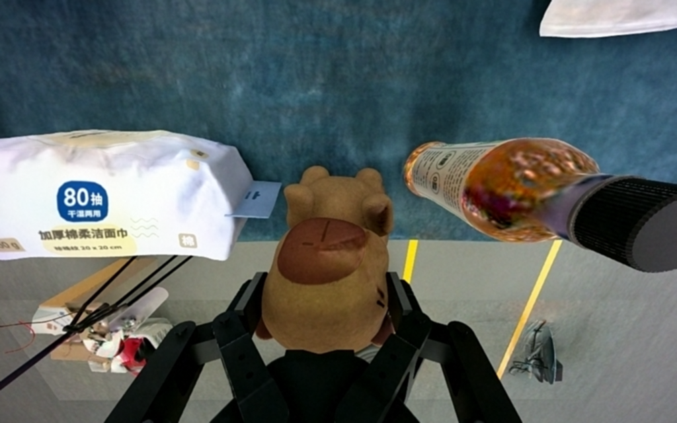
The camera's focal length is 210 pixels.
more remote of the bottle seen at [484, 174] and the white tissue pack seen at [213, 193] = The white tissue pack
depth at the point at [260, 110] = 25 cm
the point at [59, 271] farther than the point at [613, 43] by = 97 cm
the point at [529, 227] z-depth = 11 cm
